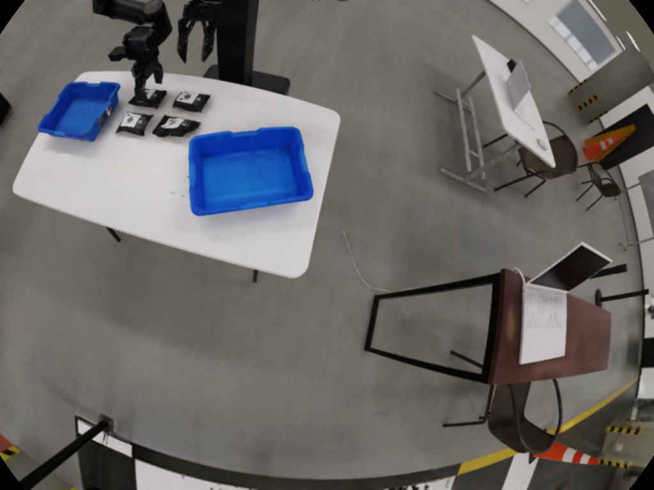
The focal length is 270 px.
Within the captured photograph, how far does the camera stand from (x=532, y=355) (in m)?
0.606

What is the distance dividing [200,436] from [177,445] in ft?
0.550

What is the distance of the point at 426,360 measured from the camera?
5.032 ft

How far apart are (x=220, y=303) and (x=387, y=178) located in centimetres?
132.3

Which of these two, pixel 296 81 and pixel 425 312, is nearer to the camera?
pixel 425 312

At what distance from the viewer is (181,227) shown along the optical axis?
25.60 inches

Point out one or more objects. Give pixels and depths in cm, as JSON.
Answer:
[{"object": "black packet", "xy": [165, 126], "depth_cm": 66.1}, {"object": "desk", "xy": [505, 350], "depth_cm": 59.5}, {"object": "blue bin", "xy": [92, 106], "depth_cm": 63.3}, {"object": "white table", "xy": [522, 130], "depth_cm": 126.8}, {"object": "laptop", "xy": [545, 315], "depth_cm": 65.6}]

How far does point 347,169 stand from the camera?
1707 mm

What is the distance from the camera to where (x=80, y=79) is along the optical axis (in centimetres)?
63.6

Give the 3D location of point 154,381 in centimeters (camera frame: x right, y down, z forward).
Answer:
(-93.3, 73.9, 111.3)

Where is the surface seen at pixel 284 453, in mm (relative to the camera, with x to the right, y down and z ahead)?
(-241, 1183, 1187)

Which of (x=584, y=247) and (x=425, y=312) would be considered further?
(x=425, y=312)

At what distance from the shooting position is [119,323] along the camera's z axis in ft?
3.713

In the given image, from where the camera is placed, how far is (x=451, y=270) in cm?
173.7

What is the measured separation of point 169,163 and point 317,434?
59.32 inches

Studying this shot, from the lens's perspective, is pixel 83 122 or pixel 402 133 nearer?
pixel 83 122

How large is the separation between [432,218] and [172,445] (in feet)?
7.274

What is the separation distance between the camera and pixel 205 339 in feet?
4.105
